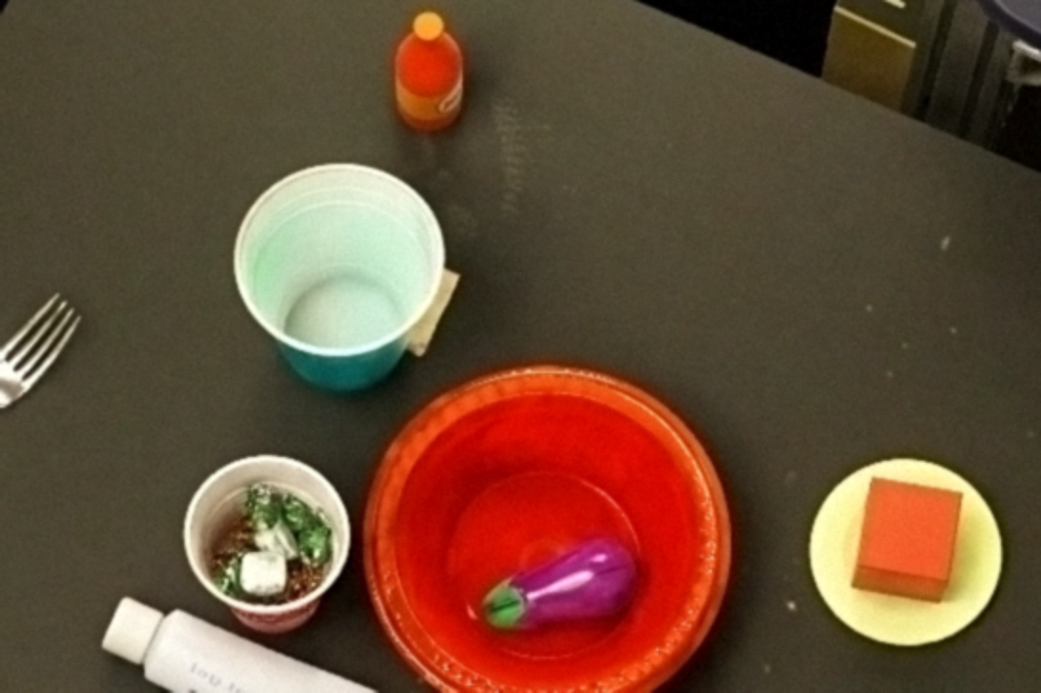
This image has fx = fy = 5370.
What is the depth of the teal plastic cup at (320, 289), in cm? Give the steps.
Real size ≈ 10.6 cm
Opposite edges: (283, 355), (388, 173)
Size in pixels = √((388 - 283)² + (355 - 173)²) = 210 px
Depth = focal length · real size / size in pixels = 5370 · 10.6 / 210 = 271.1 cm
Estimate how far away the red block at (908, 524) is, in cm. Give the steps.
Real size ≈ 6.0 cm
Opposite edges: (897, 595), (916, 483)
Size in pixels = √((916 - 897)² + (595 - 483)²) = 114 px
Depth = focal length · real size / size in pixels = 5370 · 6.0 / 114 = 282.6 cm
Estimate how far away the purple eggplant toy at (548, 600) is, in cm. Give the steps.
Real size ≈ 7.6 cm
Opposite edges: (492, 626), (633, 562)
Size in pixels = √((633 - 492)² + (626 - 562)²) = 155 px
Depth = focal length · real size / size in pixels = 5370 · 7.6 / 155 = 263.3 cm
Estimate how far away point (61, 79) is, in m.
2.744
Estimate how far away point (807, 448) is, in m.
2.712
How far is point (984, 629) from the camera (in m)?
2.687
